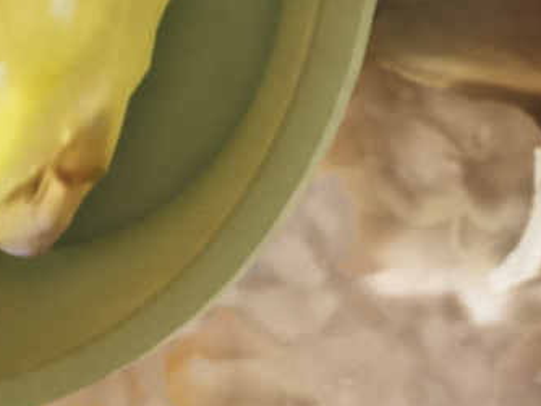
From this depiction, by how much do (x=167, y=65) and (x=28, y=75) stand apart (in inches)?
2.39

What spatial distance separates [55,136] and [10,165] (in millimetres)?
17

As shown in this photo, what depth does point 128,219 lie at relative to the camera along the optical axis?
304 millimetres

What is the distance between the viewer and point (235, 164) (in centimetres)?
24.7

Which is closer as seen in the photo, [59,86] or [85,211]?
[59,86]

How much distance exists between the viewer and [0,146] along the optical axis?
250 millimetres

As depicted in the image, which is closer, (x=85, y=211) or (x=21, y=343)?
(x=21, y=343)

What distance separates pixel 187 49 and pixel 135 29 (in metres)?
0.028

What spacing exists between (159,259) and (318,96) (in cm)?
7.5

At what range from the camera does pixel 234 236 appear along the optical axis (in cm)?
21.0

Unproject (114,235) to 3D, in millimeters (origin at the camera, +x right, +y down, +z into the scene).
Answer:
(-58, 12, 304)

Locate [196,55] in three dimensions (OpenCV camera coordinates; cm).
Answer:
(-2.6, -5.2, 29.2)

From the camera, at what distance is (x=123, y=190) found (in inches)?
11.94

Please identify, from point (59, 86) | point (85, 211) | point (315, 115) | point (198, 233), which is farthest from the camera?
point (85, 211)

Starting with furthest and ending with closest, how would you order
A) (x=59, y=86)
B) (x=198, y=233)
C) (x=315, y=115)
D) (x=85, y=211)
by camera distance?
1. (x=85, y=211)
2. (x=59, y=86)
3. (x=198, y=233)
4. (x=315, y=115)

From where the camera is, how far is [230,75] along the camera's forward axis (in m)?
0.290

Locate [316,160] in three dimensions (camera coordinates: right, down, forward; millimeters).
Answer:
(12, -11, 209)

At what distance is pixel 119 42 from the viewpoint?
0.264m

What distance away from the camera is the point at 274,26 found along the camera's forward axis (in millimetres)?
284

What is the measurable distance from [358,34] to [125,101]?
10.4 centimetres

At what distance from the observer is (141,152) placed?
300 mm

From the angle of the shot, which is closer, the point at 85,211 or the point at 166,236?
the point at 166,236

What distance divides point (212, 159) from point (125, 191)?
0.118 feet
